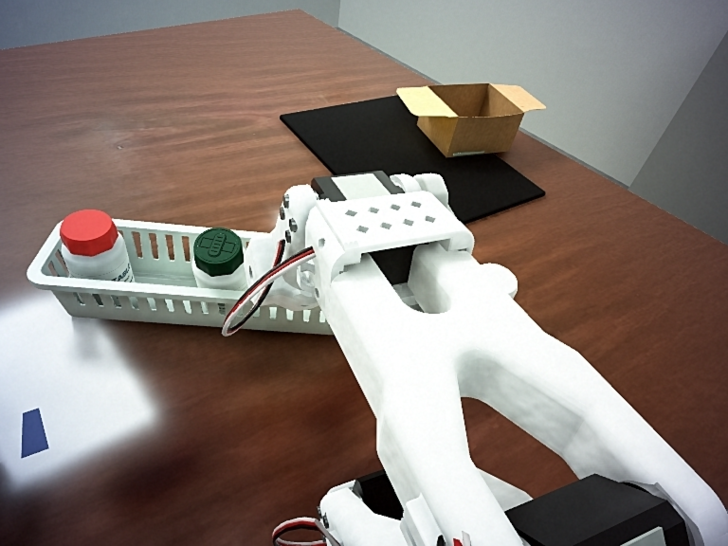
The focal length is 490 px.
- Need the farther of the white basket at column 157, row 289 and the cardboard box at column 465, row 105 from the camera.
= cardboard box
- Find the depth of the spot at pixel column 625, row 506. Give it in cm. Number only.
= 10.1
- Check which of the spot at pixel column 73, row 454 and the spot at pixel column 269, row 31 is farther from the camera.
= spot at pixel column 269, row 31
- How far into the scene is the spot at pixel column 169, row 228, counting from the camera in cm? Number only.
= 42.4
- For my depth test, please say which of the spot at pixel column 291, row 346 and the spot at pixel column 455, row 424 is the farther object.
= spot at pixel column 291, row 346
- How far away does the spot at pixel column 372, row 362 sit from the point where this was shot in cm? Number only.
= 13.1
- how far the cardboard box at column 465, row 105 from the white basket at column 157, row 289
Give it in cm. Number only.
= 54.1
